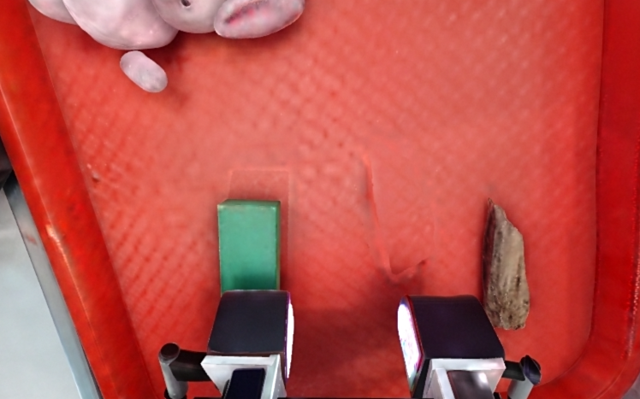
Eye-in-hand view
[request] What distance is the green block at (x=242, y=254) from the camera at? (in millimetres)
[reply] About 148 mm from the camera.
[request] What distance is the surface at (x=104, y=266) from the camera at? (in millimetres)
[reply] About 162 mm from the camera.
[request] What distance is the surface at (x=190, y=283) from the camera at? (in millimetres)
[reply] About 167 mm from the camera.
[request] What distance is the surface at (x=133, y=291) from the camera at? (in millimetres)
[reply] About 169 mm from the camera.
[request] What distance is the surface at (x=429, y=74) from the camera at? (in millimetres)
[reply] About 143 mm from the camera.
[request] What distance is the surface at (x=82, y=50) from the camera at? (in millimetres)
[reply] About 140 mm from the camera.
